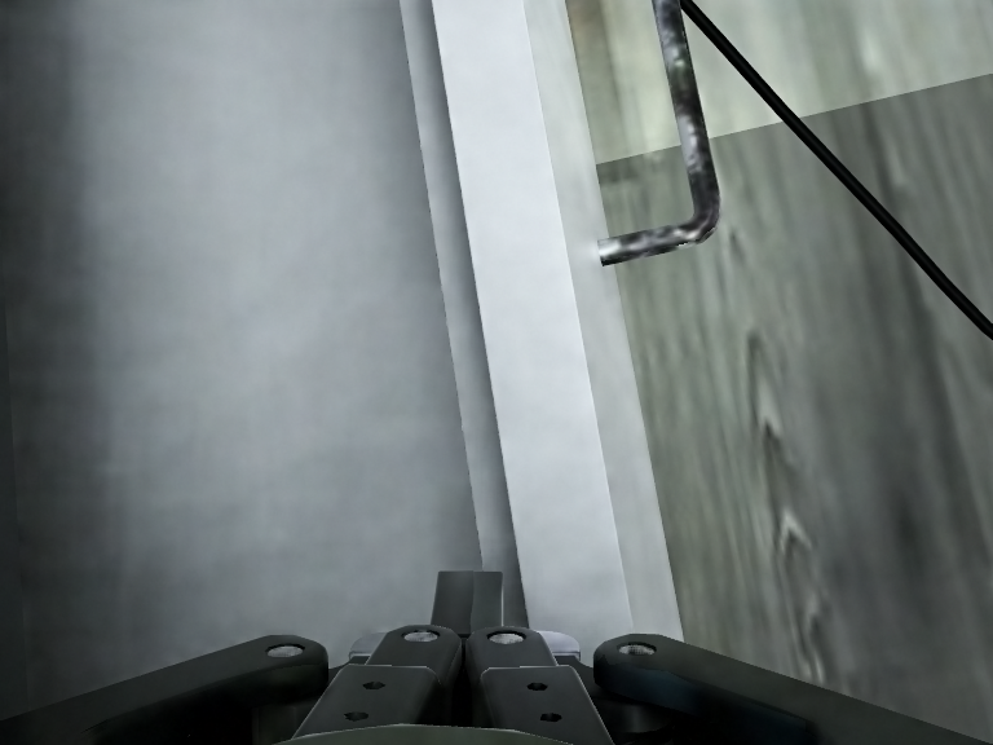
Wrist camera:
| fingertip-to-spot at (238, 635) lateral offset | 7.5 centimetres to the left |
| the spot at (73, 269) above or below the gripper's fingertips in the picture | Above |
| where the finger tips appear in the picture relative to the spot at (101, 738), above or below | Above |
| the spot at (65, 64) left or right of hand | Left |
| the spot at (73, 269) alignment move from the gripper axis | 14.1 centimetres to the left, then 6.7 centimetres up |
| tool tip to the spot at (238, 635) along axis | 12.9 centimetres |
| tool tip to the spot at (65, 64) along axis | 20.1 centimetres |
